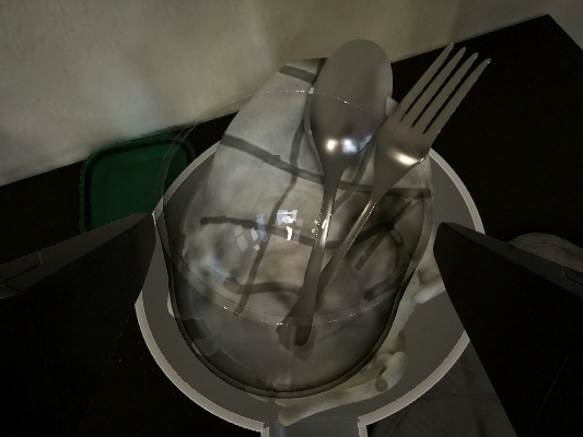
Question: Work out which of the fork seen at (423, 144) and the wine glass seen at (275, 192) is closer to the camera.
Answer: fork

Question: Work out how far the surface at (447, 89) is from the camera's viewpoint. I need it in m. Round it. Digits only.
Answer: 0.16

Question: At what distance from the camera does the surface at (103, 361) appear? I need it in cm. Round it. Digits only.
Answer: 9

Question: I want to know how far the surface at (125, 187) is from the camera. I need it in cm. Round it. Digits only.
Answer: 29

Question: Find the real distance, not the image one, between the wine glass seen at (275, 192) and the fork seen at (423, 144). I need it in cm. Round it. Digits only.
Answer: 7

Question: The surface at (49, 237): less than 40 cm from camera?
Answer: Yes.

